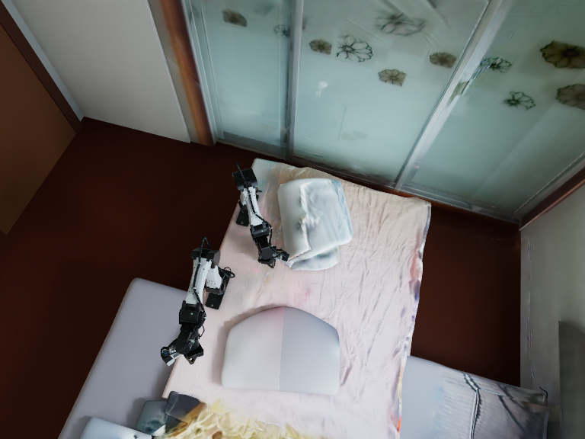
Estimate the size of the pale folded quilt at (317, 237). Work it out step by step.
True size ≈ 48.5 cm
Edges: (310, 178), (322, 269)
Size in pixels = √((322 - 310)² + (269 - 178)²) = 92 px
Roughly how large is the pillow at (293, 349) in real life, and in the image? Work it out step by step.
True size ≈ 51.6 cm
Edges: (226, 345), (339, 353)
Size in pixels = √((339 - 226)² + (353 - 345)²) = 113 px
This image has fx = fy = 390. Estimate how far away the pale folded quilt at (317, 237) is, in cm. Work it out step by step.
Depth = focal length × true size / size in pixels = 390 × 48.5 / 92 = 205.6 cm
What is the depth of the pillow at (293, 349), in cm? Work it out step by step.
Depth = focal length × true size / size in pixels = 390 × 51.6 / 113 = 178.1 cm
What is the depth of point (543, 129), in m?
1.961
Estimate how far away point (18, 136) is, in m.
2.343
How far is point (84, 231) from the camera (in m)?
2.480
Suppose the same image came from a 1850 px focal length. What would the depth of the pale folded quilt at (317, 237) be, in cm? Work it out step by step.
Depth = focal length × true size / size in pixels = 1850 × 48.5 / 92 = 975.3 cm
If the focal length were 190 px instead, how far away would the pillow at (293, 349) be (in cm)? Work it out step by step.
Depth = focal length × true size / size in pixels = 190 × 51.6 / 113 = 86.8 cm
